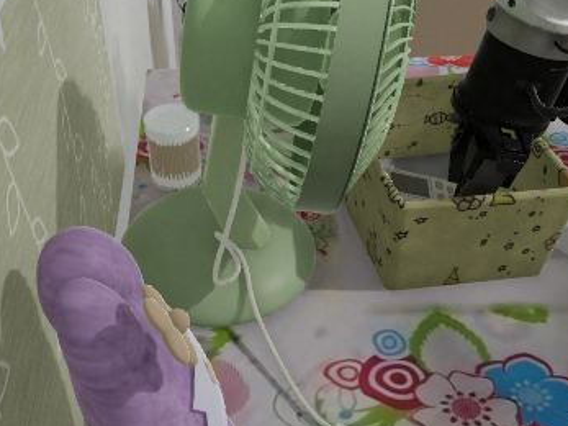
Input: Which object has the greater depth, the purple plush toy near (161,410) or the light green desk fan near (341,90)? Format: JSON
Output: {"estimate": "light green desk fan"}
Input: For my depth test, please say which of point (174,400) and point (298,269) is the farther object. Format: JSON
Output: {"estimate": "point (298,269)"}
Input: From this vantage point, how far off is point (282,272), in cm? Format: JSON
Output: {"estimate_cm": 59.9}
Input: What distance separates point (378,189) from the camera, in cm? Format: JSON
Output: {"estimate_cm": 59.0}
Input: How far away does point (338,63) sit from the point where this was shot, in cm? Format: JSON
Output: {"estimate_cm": 37.8}
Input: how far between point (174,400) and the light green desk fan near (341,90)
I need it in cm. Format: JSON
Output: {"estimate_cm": 18.8}
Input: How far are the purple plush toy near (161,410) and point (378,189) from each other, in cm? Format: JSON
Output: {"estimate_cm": 33.0}
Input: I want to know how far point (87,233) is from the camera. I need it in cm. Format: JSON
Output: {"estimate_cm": 33.9}
